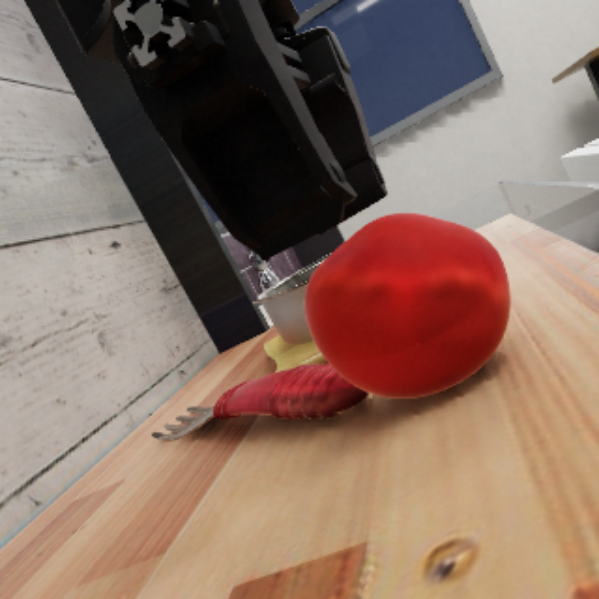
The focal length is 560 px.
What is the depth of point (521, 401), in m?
0.126
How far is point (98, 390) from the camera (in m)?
0.311
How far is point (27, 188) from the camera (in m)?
0.330
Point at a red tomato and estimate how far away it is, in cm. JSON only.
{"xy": [403, 272], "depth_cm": 13.6}
